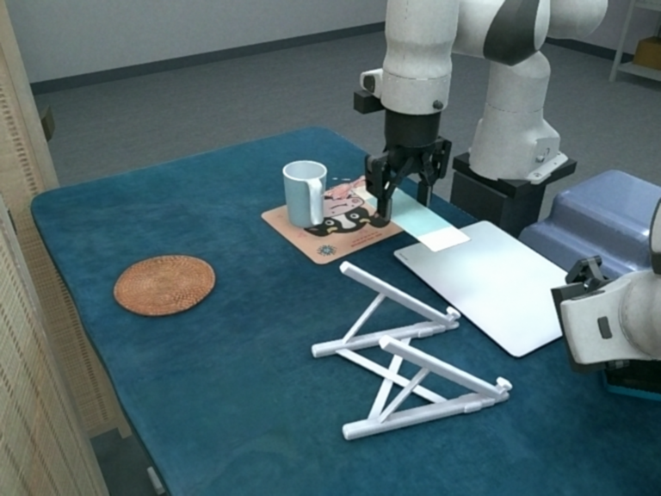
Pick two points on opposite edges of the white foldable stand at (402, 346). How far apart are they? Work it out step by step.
True size: about 18.6 cm
Edge pixels: (377, 278), (431, 420)
Size in pixels = sqrt((431 - 377)^2 + (420 - 278)^2) = 152 px
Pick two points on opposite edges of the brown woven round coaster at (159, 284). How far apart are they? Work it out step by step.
True size: about 15.2 cm
Edge pixels: (115, 285), (213, 285)
Size in pixels = 213 - 115 = 98 px
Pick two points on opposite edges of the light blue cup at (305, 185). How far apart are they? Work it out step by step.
True size: about 12.2 cm
Edge pixels: (305, 161), (305, 228)
Size in pixels = 228 - 161 = 67 px
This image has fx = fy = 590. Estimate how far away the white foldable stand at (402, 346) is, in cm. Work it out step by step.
Depth = focal length * true size / size in pixels = 590 * 18.6 / 152 = 72.2 cm
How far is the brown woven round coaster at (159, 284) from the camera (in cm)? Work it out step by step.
Depth = focal length * true size / size in pixels = 590 * 15.2 / 98 = 91.5 cm
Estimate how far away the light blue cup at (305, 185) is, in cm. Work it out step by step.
Depth = focal length * true size / size in pixels = 590 * 12.2 / 67 = 107.4 cm
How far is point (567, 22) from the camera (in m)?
1.00
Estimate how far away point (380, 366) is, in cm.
77.8
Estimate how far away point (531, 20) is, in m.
0.71
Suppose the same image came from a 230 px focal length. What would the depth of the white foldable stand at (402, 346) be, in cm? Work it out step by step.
Depth = focal length * true size / size in pixels = 230 * 18.6 / 152 = 28.1 cm
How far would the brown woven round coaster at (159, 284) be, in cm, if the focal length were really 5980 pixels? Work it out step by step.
Depth = focal length * true size / size in pixels = 5980 * 15.2 / 98 = 927.5 cm
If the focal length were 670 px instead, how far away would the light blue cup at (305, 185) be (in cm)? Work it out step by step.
Depth = focal length * true size / size in pixels = 670 * 12.2 / 67 = 122.0 cm
